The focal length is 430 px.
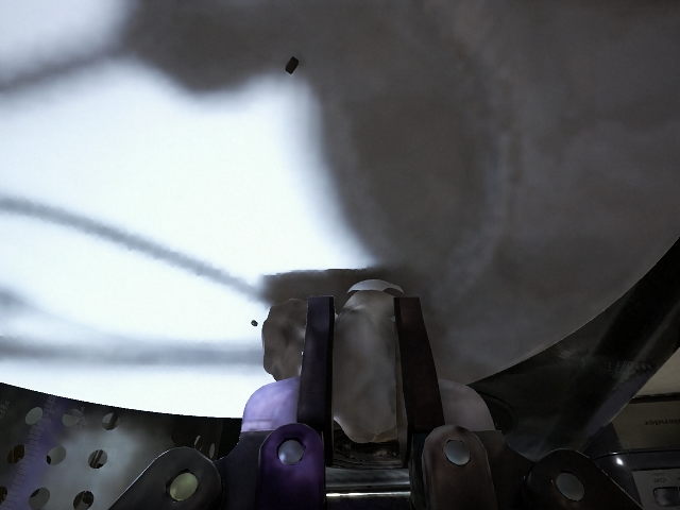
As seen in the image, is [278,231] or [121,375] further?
[121,375]

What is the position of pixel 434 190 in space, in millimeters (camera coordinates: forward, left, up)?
(98, -22, 15)

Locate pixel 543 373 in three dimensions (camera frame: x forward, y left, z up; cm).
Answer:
(22.5, -10.8, -6.3)

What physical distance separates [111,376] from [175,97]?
128mm

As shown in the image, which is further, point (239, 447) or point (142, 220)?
point (142, 220)

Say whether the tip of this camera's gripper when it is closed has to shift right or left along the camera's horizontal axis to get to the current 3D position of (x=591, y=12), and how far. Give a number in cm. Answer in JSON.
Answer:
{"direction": "right", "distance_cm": 3.0}

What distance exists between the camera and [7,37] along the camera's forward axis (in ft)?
0.236

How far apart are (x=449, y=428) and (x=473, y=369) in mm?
70

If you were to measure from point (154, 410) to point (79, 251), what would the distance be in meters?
0.091

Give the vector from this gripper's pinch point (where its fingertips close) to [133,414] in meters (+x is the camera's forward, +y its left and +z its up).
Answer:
(0.069, 0.098, -0.053)

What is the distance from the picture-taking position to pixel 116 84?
0.078m

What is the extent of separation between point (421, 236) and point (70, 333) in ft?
0.411

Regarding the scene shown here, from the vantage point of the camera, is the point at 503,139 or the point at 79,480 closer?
the point at 503,139

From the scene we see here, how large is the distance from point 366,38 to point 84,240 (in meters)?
0.090

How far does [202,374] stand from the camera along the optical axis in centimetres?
16.9

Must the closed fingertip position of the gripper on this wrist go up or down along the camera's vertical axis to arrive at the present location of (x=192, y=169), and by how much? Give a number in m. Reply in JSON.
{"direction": "up", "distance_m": 0.037}

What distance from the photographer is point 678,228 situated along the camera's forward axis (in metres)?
0.087

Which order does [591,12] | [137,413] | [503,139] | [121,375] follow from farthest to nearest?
[137,413]
[121,375]
[503,139]
[591,12]

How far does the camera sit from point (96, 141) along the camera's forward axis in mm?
88

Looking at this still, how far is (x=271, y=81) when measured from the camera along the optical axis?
0.078m

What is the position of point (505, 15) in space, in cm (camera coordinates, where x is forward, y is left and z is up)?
(6.4, -2.5, 3.6)

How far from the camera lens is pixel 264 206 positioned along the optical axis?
10.3 centimetres

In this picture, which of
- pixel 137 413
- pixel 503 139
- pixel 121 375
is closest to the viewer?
pixel 503 139

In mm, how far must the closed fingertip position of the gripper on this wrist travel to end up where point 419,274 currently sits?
21

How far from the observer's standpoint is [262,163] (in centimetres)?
9.2

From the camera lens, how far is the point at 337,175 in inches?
3.75

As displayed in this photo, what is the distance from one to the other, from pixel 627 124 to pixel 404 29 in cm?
4.2
